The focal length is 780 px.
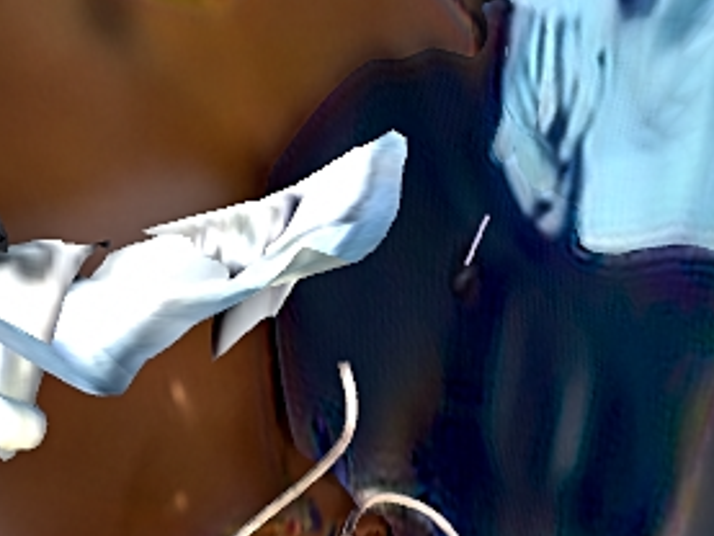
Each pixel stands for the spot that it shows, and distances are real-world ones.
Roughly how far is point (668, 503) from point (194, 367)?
0.377 metres

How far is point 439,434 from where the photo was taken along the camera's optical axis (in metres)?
0.435

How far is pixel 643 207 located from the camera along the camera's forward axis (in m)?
0.511

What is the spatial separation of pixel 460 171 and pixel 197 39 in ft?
0.612

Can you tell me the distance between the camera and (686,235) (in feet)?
1.693

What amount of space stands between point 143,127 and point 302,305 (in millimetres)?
112

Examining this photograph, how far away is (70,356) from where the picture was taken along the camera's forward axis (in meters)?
0.196

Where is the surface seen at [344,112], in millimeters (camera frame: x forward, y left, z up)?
(388, 8, 75)

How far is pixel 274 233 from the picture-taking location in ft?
0.857

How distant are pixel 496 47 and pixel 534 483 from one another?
263 millimetres

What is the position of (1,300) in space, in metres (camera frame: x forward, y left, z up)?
(0.188, 0.090, -0.008)

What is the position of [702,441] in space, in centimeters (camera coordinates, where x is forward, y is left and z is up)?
(54.3, -22.6, -11.7)

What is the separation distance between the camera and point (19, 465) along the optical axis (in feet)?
0.881

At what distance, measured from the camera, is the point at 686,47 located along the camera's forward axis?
488 mm

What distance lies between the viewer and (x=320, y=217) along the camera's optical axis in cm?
26.9

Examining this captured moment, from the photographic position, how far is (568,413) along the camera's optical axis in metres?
0.495
